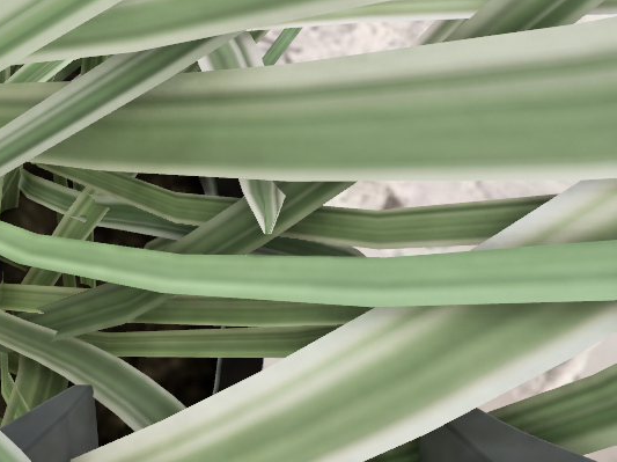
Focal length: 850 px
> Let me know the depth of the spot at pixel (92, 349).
About 13 cm
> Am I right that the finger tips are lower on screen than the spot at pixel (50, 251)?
Yes
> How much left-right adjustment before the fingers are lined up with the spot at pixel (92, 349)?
Left by 2 cm
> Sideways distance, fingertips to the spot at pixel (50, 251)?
Left by 3 cm
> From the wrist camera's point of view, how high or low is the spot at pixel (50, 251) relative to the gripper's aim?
Up by 2 cm
